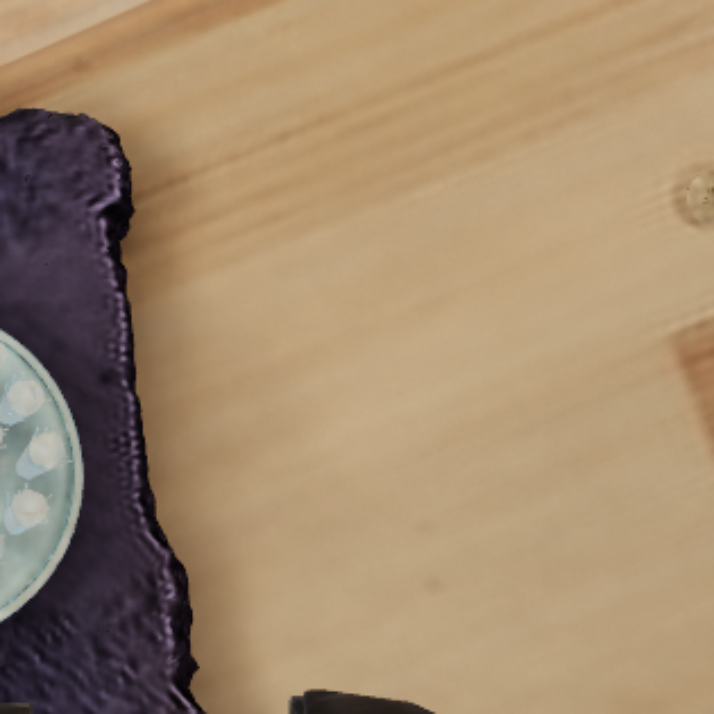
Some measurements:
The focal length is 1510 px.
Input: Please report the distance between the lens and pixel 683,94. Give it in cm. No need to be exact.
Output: Pixel 683,94 sits about 21 cm away.
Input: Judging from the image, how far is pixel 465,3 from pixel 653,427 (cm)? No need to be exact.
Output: Roughly 6 cm.
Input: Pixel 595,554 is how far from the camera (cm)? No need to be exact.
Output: Depth: 21 cm.
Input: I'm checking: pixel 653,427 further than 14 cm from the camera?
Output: yes
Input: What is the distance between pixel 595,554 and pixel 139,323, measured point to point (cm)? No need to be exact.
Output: Best guess: 7 cm.
